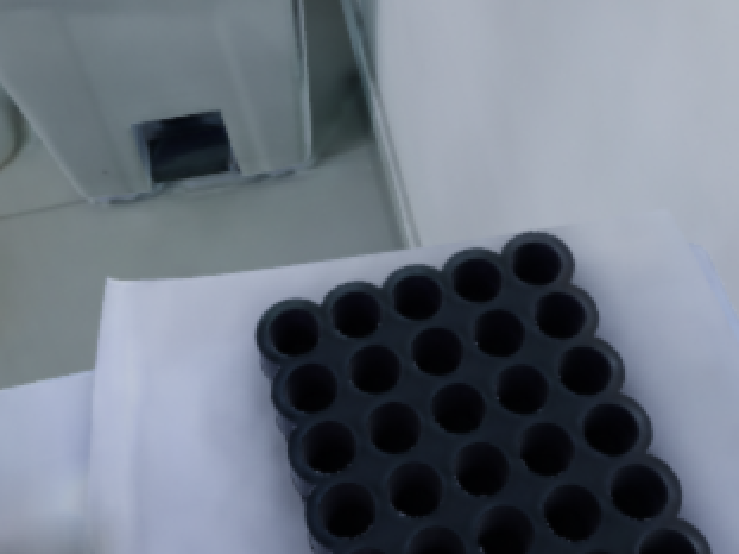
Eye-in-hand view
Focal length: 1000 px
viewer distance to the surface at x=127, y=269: 1.251 m
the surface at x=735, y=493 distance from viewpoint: 0.274 m
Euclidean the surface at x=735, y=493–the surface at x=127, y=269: 1.059 m
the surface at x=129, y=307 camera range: 0.301 m
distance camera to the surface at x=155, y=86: 1.097 m
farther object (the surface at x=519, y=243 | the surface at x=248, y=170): the surface at x=248, y=170
